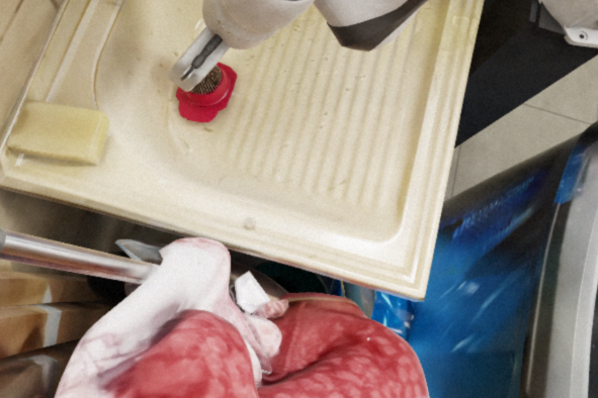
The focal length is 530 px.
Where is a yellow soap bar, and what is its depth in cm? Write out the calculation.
Location: (84, 143)
Opposite edges: (54, 158), (63, 105)
Size in pixels = √((63 − 54)² + (158 − 105)²) = 54 px
Physical size ≈ 6.6 cm
Distance = focal length × physical size / size in pixels = 530 × 6.6 / 54 = 64.8 cm
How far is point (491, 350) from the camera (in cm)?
81.2
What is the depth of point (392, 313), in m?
1.21
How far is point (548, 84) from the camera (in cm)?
101.3
